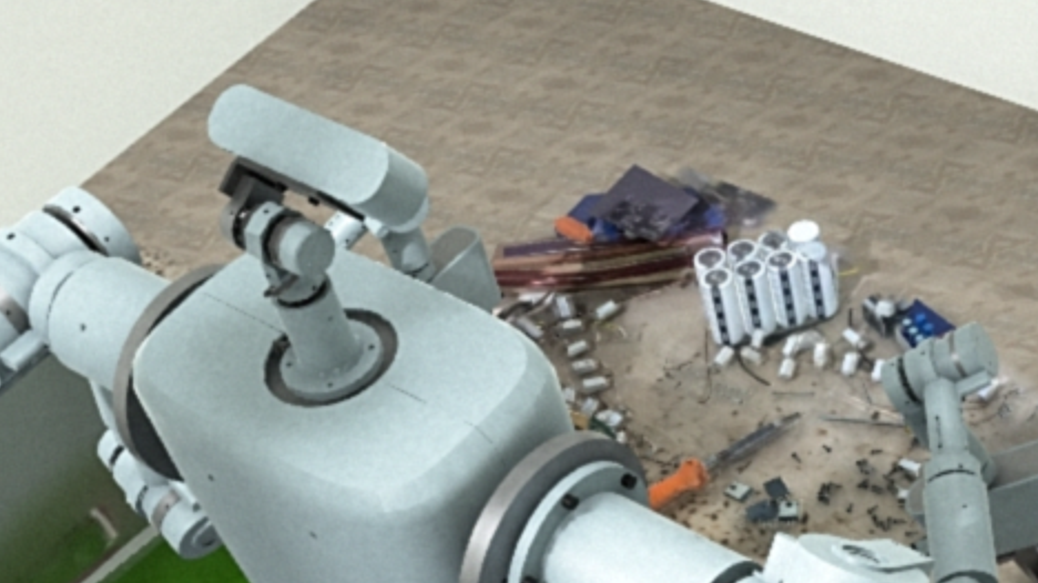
Let me know whether the white capacitor bank exceeds 1 foot in width. True or false? False
Tell me the distance from the camera to the white capacitor bank. Roughly is fine. Roughly 8 feet
Tell me how far into the scene the dark rectangular block near <637, 191> sits, measured from the camera. Roughly is fine. Roughly 8 feet
